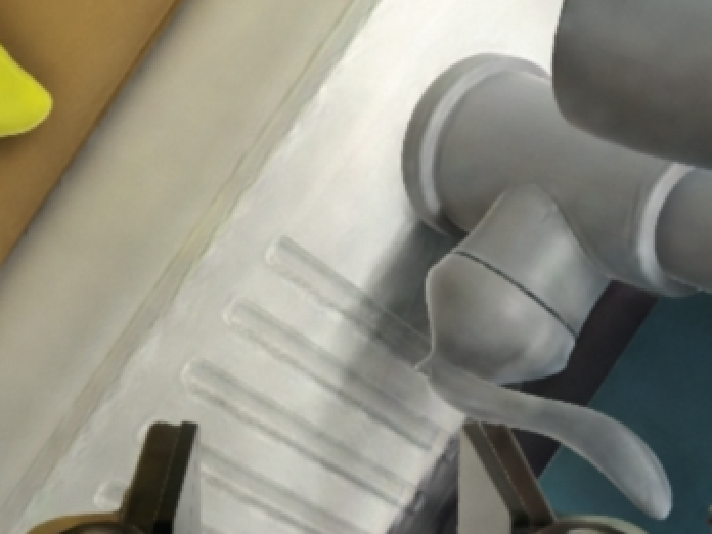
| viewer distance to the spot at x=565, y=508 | 28.0 cm |
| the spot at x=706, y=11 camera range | 12.9 cm |
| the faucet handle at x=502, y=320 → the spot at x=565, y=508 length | 5.5 cm |
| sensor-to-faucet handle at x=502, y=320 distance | 25.6 cm |
